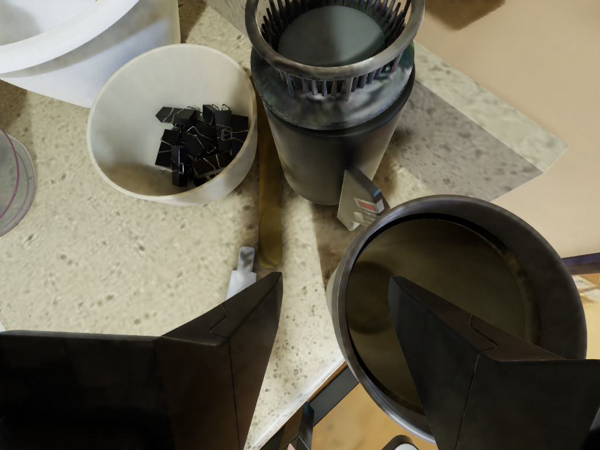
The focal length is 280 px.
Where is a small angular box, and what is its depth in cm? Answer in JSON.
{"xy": [360, 200], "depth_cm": 20.1}
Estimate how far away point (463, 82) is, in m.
0.203
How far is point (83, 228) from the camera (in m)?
0.314
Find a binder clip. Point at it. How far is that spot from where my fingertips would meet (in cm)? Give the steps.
Where the fingertips would meet: at (335, 286), depth ≈ 11.0 cm
Binder clip: at (200, 140), depth ≈ 30.1 cm
Ahead = object depth - fingertip depth = 30.1 - 11.0 = 19.1 cm
Right of the fingertips ≈ -12.3 cm
Down from the fingertips ≈ -11.7 cm
Straight-line distance = sqrt(ahead^2 + right^2 + down^2) = sqrt(19.1^2 + (-12.3)^2 + (-11.7)^2) = 25.6 cm
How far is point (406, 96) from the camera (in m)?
0.173
